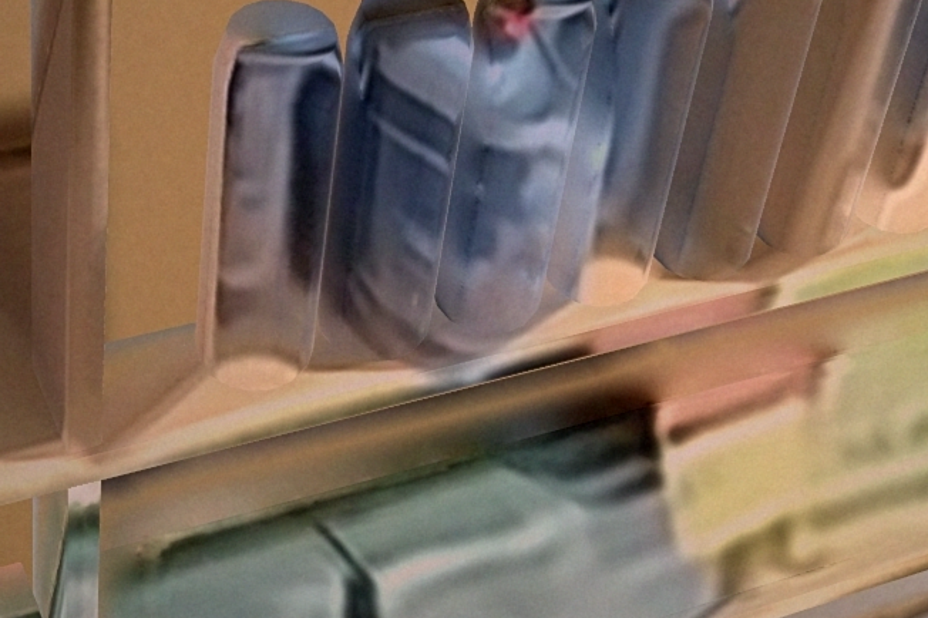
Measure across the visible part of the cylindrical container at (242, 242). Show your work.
Real size: about 6.3 cm
Opposite edges: (205, 191), (329, 199)
Size in pixels = sqrt((329 - 205)^2 + (199 - 191)^2) = 124 px
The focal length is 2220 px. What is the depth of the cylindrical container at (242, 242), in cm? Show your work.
Depth = focal length * real size / size in pixels = 2220 * 6.3 / 124 = 112.8 cm
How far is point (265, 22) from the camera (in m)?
1.074
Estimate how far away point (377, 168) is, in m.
1.125
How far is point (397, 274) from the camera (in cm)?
117.3
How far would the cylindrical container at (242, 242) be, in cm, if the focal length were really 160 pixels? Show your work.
Depth = focal length * real size / size in pixels = 160 * 6.3 / 124 = 8.1 cm
